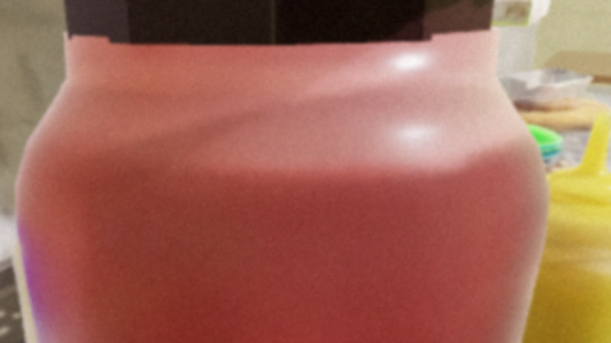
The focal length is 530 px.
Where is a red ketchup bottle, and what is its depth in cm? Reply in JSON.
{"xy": [283, 270], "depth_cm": 4.2}
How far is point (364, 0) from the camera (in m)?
0.043
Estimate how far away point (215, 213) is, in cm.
4.3
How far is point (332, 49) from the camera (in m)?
0.044
